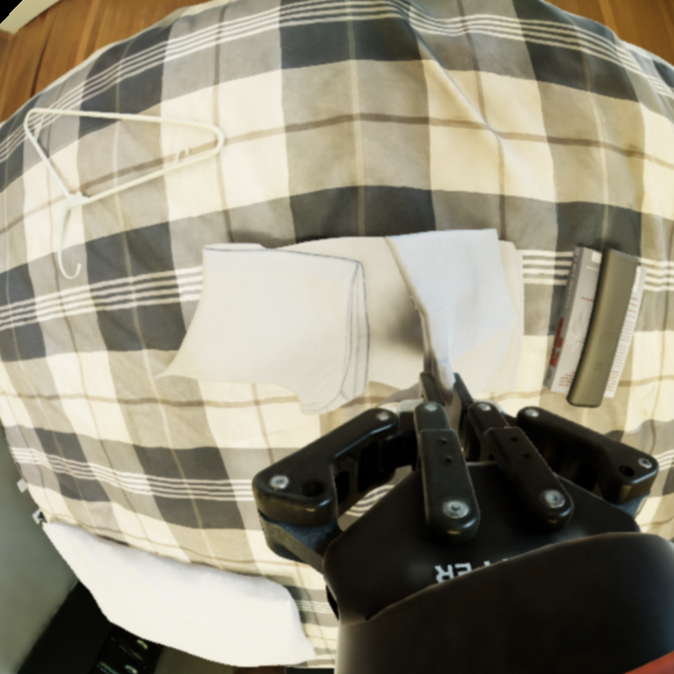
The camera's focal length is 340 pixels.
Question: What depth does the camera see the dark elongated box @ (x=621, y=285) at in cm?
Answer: The camera depth at the dark elongated box @ (x=621, y=285) is 27 centimeters.

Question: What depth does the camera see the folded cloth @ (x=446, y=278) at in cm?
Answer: The camera depth at the folded cloth @ (x=446, y=278) is 19 centimeters.

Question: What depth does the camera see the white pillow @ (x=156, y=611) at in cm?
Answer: The camera depth at the white pillow @ (x=156, y=611) is 48 centimeters.

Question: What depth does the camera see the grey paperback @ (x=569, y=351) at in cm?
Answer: The camera depth at the grey paperback @ (x=569, y=351) is 32 centimeters.

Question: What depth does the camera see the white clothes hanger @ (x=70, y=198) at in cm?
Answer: The camera depth at the white clothes hanger @ (x=70, y=198) is 34 centimeters.

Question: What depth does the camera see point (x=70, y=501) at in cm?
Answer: The camera depth at point (x=70, y=501) is 51 centimeters.

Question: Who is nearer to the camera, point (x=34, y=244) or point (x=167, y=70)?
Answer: The nearer to the camera, of point (x=34, y=244) and point (x=167, y=70), is point (x=167, y=70).

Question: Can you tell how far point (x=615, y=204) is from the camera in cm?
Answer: The distance between the lens and point (x=615, y=204) is 28 centimeters.

